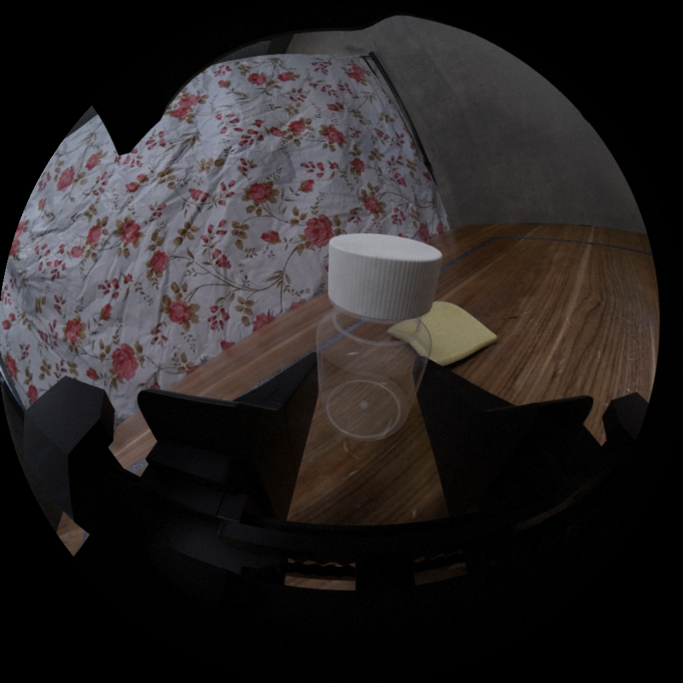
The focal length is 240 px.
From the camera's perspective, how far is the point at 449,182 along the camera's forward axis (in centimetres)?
71.5

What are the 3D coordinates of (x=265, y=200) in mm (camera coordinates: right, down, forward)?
(-186, -344, 486)

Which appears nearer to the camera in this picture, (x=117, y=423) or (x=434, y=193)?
(x=117, y=423)

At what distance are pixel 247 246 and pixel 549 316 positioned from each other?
0.580 metres

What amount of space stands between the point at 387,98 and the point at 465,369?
3.204ft

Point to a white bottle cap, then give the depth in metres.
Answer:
[373,269], 0.059 metres

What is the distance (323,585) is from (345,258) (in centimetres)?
15.9

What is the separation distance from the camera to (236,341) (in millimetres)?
533

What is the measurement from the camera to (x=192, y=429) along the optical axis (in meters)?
0.040

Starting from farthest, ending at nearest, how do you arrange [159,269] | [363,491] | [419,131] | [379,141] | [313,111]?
[419,131] → [379,141] → [313,111] → [159,269] → [363,491]

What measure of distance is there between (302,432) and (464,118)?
978 millimetres

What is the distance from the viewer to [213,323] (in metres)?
0.499

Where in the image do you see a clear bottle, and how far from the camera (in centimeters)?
(357, 357), 7.4 centimeters

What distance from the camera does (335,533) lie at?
0.038 meters

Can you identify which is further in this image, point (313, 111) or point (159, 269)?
point (313, 111)

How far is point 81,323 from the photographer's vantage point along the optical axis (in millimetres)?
321

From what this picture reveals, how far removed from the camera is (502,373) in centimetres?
16.3

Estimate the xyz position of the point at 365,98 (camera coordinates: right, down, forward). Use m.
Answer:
(0.082, -0.823, 0.495)

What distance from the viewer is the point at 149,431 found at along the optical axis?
0.311 m
